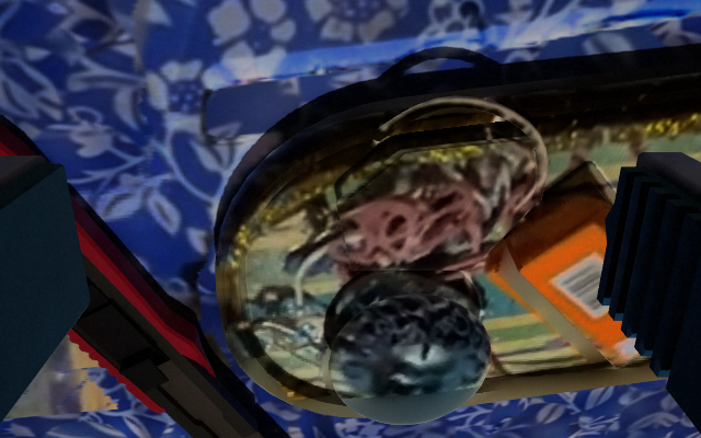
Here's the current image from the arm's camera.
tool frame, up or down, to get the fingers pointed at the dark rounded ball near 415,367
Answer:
down
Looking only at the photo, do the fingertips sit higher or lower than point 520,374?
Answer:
higher
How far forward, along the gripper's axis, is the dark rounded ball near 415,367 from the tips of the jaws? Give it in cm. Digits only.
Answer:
7.5
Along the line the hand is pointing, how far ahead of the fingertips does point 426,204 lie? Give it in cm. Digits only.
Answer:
7.9
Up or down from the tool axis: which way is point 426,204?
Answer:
down
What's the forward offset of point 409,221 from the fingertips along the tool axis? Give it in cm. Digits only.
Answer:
8.0
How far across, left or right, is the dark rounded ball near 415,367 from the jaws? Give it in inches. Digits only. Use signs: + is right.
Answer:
0.9
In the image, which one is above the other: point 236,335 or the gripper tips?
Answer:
the gripper tips
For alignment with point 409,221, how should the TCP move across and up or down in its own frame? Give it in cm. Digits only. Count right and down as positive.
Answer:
1.9, 3.3
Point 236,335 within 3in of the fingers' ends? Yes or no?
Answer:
no
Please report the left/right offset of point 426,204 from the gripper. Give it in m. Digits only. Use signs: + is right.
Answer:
0.023
